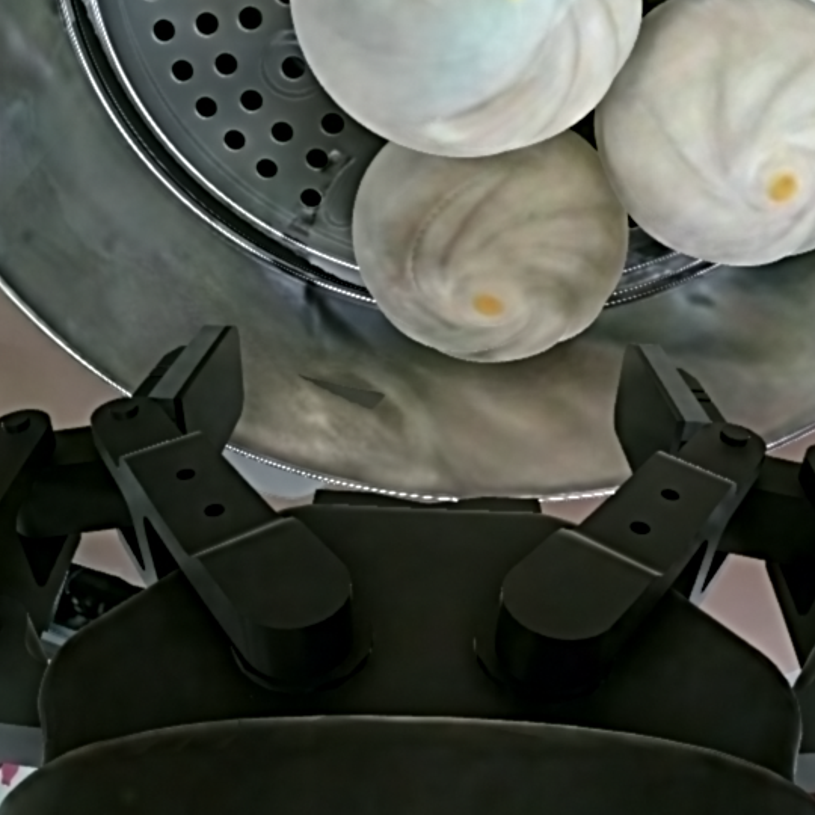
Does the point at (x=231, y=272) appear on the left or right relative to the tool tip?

Left

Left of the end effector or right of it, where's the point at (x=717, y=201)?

Right

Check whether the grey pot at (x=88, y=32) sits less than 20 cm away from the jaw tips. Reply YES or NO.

YES

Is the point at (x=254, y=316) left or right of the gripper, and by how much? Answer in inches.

Left: 2.2 in

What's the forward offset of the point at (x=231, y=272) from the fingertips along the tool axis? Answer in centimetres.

6.1 cm

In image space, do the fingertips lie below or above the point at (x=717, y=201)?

Below

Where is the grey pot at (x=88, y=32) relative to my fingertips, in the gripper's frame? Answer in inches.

Left: 3.9 in, up: 3.3 in, forward: 1.9 in

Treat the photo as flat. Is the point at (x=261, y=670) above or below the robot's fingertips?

Below

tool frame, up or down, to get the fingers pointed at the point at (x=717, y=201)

Up

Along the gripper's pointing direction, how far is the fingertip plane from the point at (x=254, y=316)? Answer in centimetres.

5.0 cm

